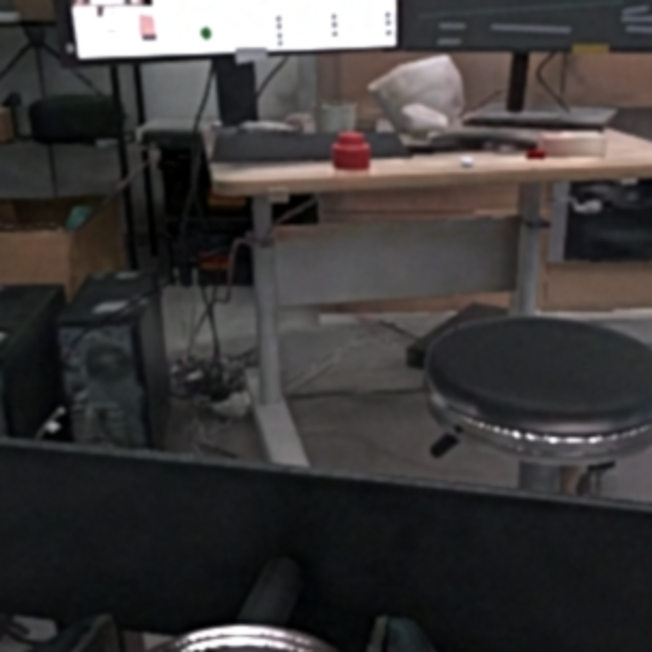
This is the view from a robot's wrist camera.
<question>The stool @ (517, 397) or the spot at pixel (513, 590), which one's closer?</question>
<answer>The spot at pixel (513, 590), I think.</answer>
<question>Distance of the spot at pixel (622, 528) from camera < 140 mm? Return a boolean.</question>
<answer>True</answer>
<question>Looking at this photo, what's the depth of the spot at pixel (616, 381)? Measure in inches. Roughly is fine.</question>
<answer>Depth: 39 in.</answer>
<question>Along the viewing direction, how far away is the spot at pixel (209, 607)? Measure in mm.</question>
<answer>107 mm from the camera.</answer>
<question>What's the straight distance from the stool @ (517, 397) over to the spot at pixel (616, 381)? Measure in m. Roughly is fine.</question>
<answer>Approximately 0.13 m.</answer>
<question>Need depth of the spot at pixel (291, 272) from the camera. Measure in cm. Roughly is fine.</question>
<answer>About 171 cm from the camera.</answer>
